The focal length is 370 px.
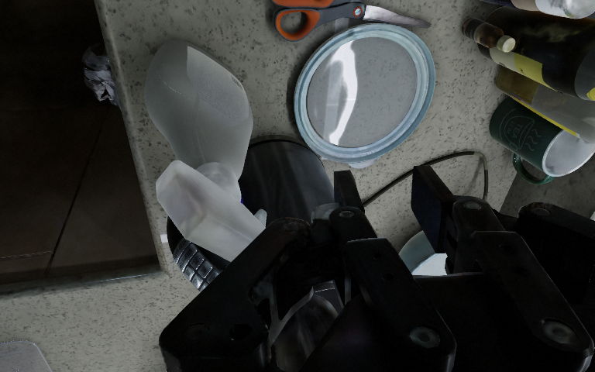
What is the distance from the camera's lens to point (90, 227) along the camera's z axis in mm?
703

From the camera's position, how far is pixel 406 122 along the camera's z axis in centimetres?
52.5

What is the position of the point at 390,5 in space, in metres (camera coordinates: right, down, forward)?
(0.108, -0.209, 0.435)

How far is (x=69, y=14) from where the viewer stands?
1.084 meters

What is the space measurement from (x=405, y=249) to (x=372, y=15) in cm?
38.0

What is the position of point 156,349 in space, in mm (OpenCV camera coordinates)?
(-260, 300, 689)

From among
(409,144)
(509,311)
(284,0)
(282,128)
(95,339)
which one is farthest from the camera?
(95,339)

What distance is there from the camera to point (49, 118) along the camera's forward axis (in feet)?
3.491

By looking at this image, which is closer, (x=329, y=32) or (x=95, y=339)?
(x=329, y=32)

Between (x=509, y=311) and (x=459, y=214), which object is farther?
(x=459, y=214)

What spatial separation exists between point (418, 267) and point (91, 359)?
588 millimetres

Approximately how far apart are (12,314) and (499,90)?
79.2cm

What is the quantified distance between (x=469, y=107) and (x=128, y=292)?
0.593m

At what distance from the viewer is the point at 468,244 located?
107mm

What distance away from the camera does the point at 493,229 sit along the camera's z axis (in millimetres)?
110

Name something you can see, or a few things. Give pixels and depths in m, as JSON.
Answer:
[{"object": "power cord", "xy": [430, 163], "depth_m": 0.581}, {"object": "light blue lid", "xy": [369, 115], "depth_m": 0.508}, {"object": "clear spray bottle", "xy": [193, 118], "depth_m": 0.287}]

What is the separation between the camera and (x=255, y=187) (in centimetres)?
41.7

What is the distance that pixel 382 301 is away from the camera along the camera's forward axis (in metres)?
0.081
